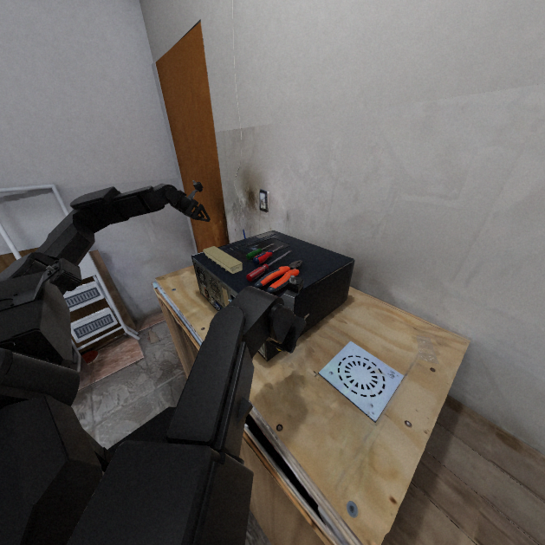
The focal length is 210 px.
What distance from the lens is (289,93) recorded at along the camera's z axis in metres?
0.79

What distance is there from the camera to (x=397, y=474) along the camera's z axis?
0.36m

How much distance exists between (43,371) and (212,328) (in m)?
0.27

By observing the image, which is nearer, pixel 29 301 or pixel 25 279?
pixel 29 301

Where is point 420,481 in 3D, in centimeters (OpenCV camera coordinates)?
(38.0, 53.4, 51.9)

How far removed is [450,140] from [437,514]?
2.910 ft

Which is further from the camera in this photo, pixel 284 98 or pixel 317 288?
pixel 284 98

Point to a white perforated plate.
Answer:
(373, 382)

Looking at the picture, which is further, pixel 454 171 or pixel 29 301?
pixel 454 171

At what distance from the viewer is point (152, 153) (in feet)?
5.61

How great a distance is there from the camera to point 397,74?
1.761 feet

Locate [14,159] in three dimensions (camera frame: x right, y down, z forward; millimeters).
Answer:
(-1576, -687, 1281)

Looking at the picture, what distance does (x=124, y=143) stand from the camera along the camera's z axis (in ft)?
5.17

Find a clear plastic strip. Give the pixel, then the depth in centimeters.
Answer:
(426, 354), 57.0 centimeters

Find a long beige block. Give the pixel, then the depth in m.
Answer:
[230,262], 0.644 m

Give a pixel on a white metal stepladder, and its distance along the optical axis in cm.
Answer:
(101, 320), 167.2 cm

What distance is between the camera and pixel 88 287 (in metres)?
1.59

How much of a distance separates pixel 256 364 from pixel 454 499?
0.57 meters

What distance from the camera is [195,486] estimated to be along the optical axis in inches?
5.03

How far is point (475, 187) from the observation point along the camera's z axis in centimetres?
49.9

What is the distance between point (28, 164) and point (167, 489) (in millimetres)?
2064
